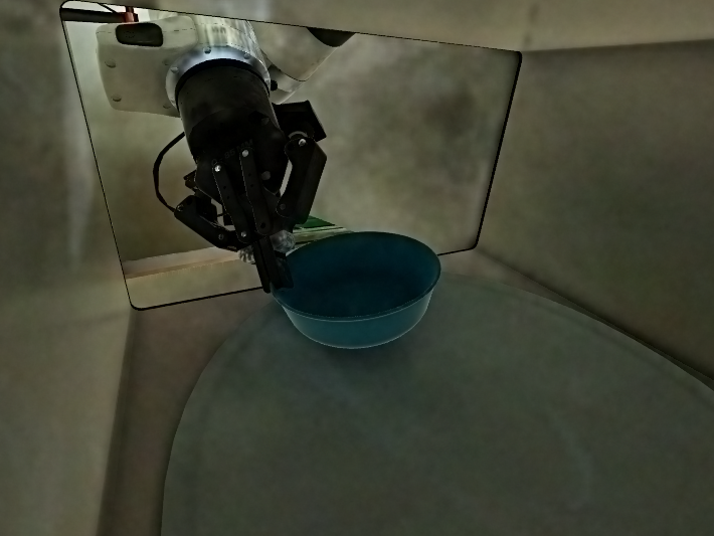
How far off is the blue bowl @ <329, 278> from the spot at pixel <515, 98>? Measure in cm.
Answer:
25.9 centimetres
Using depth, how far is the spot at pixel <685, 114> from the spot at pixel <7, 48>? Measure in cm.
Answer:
36.8 centimetres
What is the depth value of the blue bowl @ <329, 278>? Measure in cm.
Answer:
28.7 centimetres
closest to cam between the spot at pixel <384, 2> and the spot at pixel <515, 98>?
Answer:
the spot at pixel <384, 2>
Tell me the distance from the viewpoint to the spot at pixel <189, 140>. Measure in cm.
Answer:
23.9 centimetres
